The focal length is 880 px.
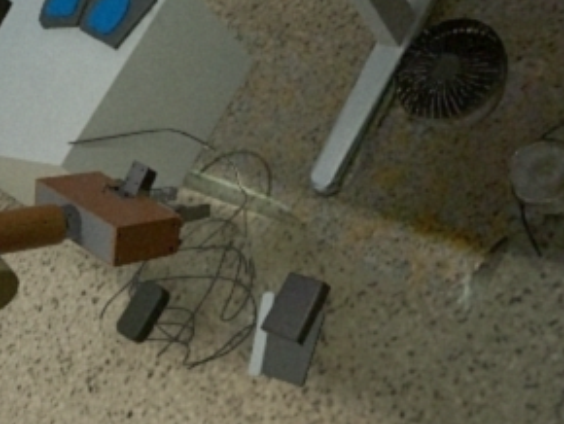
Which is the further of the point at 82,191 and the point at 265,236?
the point at 265,236

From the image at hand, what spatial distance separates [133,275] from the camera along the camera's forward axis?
6.111ft

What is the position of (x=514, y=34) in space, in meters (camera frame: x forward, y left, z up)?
(1.675, -0.435, 0.334)

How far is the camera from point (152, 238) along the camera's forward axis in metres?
0.888

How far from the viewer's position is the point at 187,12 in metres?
1.784

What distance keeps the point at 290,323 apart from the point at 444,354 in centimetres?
28.2

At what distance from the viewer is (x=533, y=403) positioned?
134.8 centimetres

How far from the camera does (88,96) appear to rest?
1706 millimetres

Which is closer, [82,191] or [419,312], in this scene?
[82,191]

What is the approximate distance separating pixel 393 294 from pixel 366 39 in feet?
1.930

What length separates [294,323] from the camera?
1.572m

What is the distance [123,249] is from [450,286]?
2.560 ft

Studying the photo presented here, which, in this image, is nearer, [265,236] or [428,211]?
[428,211]

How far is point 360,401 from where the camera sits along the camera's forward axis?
1.483 m

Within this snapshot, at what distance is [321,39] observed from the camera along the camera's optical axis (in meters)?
1.910

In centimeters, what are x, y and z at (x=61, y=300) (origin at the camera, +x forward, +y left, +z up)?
(193.2, 49.3, -19.8)

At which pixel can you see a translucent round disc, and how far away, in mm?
[531, 177], 1444 mm

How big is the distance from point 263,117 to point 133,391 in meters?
0.638

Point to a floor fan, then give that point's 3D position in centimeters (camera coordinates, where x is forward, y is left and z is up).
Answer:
(436, 92), at (160.0, -27.8, 21.6)
